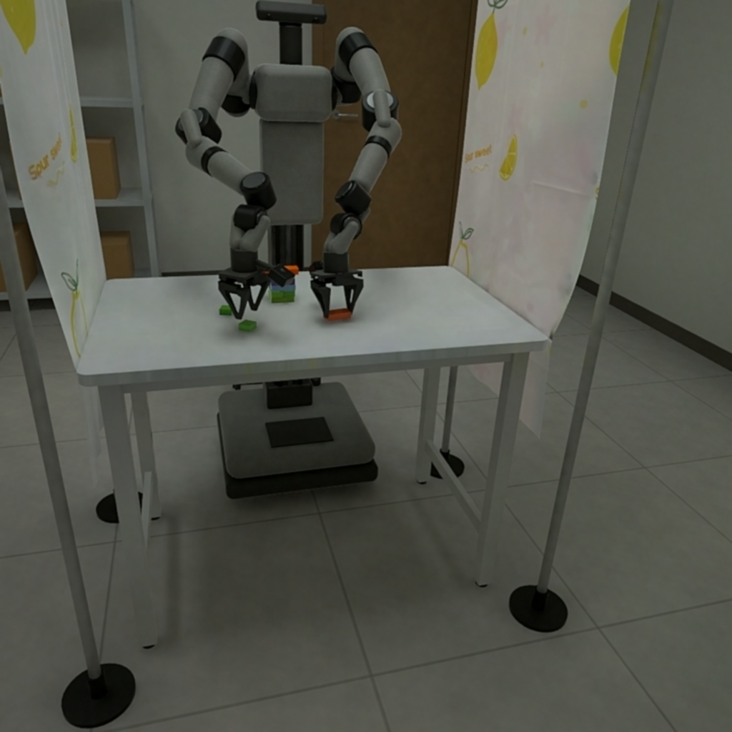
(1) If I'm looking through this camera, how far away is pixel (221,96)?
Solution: ~1.47 m.
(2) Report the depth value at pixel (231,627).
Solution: ~1.55 m.
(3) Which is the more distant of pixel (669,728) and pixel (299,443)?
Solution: Pixel (299,443).
